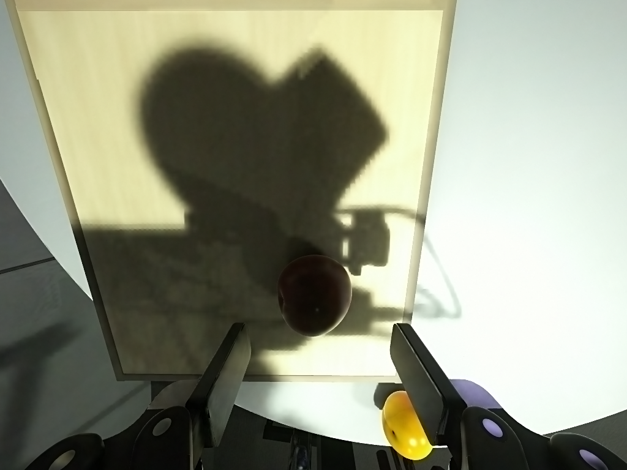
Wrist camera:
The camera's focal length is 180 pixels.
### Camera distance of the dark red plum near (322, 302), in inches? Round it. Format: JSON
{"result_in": 4}

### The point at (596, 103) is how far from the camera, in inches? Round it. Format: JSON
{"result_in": 7}

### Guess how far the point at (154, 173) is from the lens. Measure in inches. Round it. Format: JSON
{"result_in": 5}

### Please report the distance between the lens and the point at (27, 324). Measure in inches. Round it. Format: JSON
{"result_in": 22}

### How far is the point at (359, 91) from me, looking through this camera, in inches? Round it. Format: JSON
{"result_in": 5}

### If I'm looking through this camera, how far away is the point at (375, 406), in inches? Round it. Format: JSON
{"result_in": 10}

